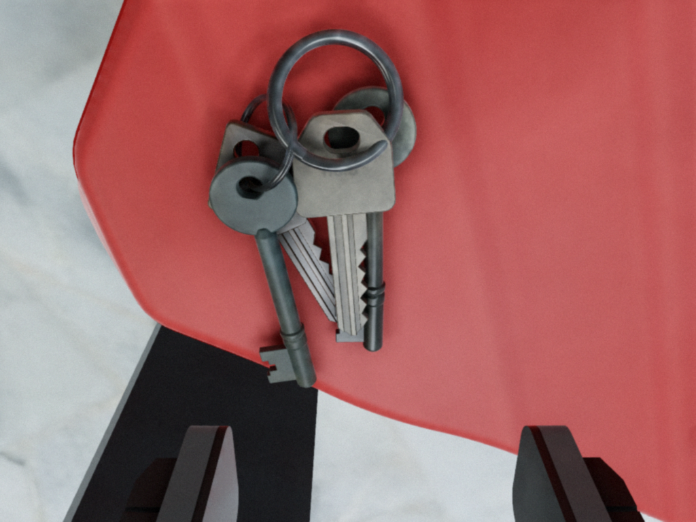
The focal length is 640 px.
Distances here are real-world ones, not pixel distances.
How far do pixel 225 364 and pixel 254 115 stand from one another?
14.88 inches

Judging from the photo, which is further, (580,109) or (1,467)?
(1,467)

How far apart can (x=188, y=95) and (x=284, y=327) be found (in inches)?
2.57

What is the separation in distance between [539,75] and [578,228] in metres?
0.043

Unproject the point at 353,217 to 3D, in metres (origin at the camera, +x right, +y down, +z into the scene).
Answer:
(0.001, -0.011, 0.158)

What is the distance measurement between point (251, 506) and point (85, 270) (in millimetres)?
381

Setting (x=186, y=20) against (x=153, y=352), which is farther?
(x=153, y=352)

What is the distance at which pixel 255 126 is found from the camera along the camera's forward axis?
6.24 inches

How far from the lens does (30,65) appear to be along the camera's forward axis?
0.587 metres

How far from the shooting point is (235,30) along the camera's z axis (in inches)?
5.82

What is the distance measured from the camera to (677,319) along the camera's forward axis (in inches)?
7.33

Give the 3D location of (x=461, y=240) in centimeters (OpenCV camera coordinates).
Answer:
(3.1, -0.5, 17.4)

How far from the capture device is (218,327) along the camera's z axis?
186 millimetres

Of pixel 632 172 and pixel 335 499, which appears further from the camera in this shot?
pixel 335 499

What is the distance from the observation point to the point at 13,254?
2.225 feet

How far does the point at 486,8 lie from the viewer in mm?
146

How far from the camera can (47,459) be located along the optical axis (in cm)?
81.5
